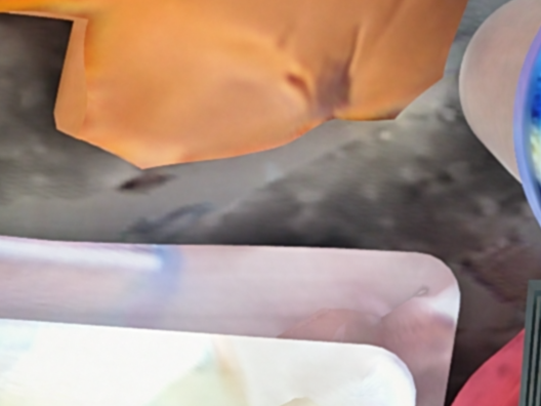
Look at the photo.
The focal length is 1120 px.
**If you stretched a string from pixel [189, 268] straight to pixel [86, 95], how long would it be?**
6.1 cm

**Looking at this photo, what's the depth of pixel [302, 68]?**
24.3 cm

**From this vantage point, how far off is pixel [133, 16]?**
24.4 cm

**How far is pixel [152, 71] from me, looking through this camera?**
24.1 cm

**which is deeper pixel [189, 268] or pixel [86, 95]**
Pixel [189, 268]

**What's the camera depth reading for pixel [424, 79]?**
26.2 cm

